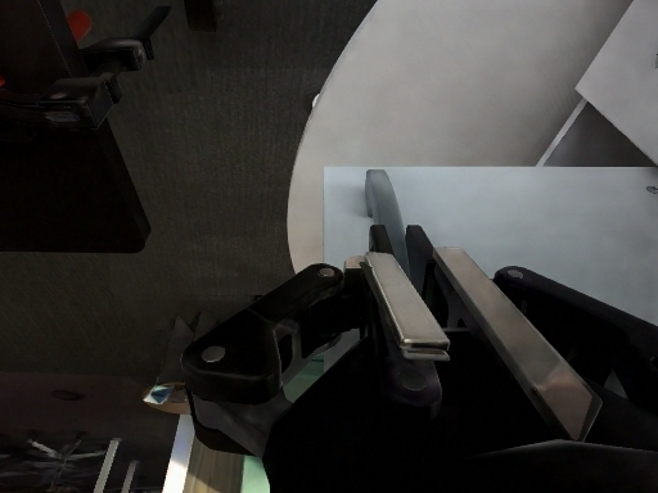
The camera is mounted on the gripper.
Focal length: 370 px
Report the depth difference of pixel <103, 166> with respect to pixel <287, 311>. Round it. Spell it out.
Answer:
Twenty-two centimetres
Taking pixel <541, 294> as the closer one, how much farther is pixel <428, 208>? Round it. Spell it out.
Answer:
Twelve centimetres
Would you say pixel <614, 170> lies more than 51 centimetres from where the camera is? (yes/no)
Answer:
No
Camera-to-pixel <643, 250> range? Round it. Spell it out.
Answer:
Twenty-one centimetres
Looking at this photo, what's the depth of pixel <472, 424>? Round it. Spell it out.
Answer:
Seven centimetres
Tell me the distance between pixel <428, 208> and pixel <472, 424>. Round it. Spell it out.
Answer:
Seventeen centimetres
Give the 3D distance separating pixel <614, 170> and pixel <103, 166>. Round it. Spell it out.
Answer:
Forty-one centimetres
